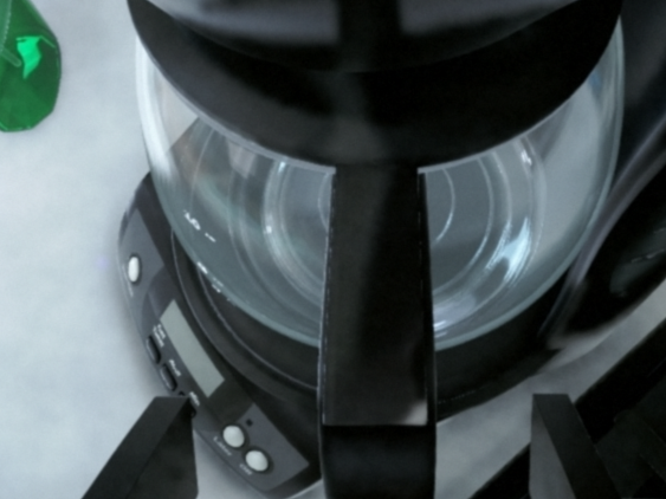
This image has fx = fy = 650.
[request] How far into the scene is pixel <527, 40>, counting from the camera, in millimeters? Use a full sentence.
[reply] The distance between the lens and pixel <527, 40> is 128 mm.
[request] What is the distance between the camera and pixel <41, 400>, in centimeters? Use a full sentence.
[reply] In camera coordinates, pixel <41, 400> has a depth of 31.2 cm.
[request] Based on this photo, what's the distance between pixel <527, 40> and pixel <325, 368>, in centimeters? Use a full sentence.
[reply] Going straight from pixel <527, 40> to pixel <325, 368> covers 7.7 cm.
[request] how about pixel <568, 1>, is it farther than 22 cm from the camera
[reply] no
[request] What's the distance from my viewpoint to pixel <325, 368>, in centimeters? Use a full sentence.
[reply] Pixel <325, 368> sits 10.6 cm from the camera.
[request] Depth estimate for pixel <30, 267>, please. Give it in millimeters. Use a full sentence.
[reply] The camera is separated from pixel <30, 267> by 335 mm.
